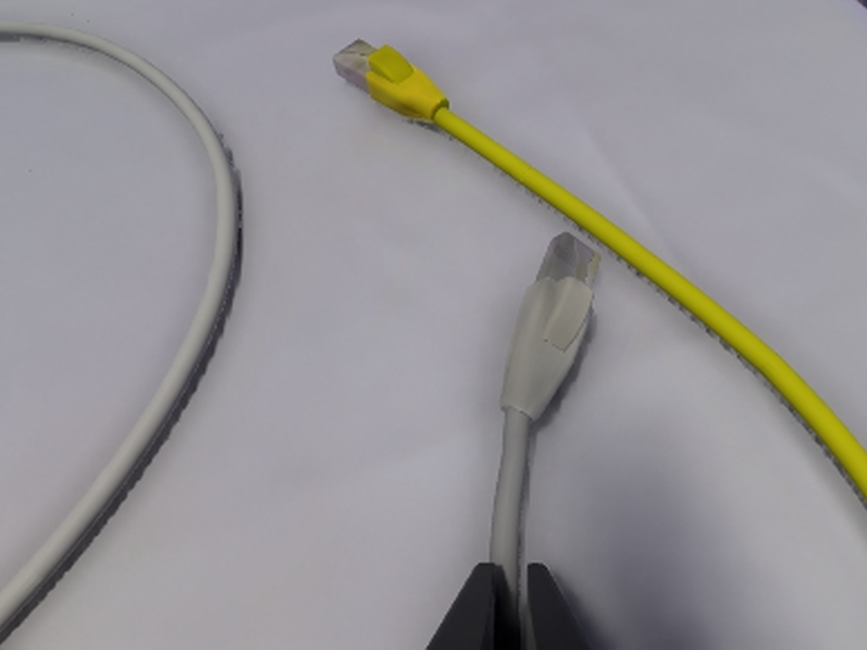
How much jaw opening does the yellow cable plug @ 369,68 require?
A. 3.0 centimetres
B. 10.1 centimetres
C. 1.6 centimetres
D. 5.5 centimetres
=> C. 1.6 centimetres
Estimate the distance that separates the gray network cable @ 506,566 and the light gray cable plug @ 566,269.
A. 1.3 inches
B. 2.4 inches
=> B. 2.4 inches
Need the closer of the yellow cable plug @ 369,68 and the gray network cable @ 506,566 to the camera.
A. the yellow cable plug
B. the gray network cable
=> B. the gray network cable
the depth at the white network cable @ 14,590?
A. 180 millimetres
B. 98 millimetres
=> B. 98 millimetres
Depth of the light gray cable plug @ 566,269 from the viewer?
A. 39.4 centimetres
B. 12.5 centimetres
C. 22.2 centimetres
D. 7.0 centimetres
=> B. 12.5 centimetres
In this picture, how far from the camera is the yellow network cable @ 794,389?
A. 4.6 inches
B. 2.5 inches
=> A. 4.6 inches
